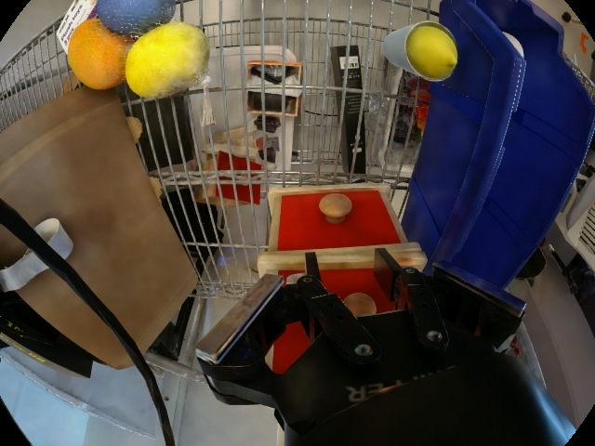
Need the closer of the red drawer box at (333,215) and the plush eggs at (178,57) to the camera.
=> The plush eggs.
please estimate depth for point (330,210)
(Unit: m)
=> Approximately 0.221 m.
From this vantage point, how far off is point (390,55) in m?
=> Approximately 0.164 m.
Is point (153,119) set back farther from the camera than point (180,71)?
=> Yes.
Tell me how far it is between the red drawer box at (333,215) and point (452,159). (Unit: m)
=> Approximately 0.120 m.
please estimate depth for point (389,43)
(Unit: m)
=> Approximately 0.155 m.
Depth reading at point (452,159) in m?
=> Approximately 0.168 m.
